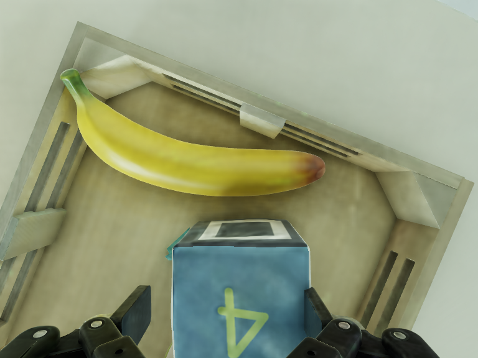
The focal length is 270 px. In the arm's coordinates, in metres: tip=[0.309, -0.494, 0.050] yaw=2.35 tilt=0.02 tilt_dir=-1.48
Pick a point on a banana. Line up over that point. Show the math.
Banana: at (269, 177)
Spot straight below the gripper: (231, 264)
Gap right in the picture: about 0.027 m
Gap up in the picture: about 0.073 m
Picture right, in the arm's axes = (cos(yaw), sin(yaw)) = (cos(2.35), sin(2.35)) = (-0.703, 0.711)
Picture up, in the arm's axes = (-sin(yaw), cos(yaw)) = (-0.711, -0.703)
Move = gap right * picture right + gap up * picture up = 0.027 * (-0.703, 0.711) + 0.073 * (-0.711, -0.703) = (-0.071, -0.032) m
Target = tip + move = (0.309, -0.494) + (-0.071, -0.032) = (0.238, -0.526) m
Length of the move = sqrt((-0.071)^2 + (-0.032)^2) = 0.078 m
Lined up before moving (within 0.02 m)? 0.078 >= 0.02, so no
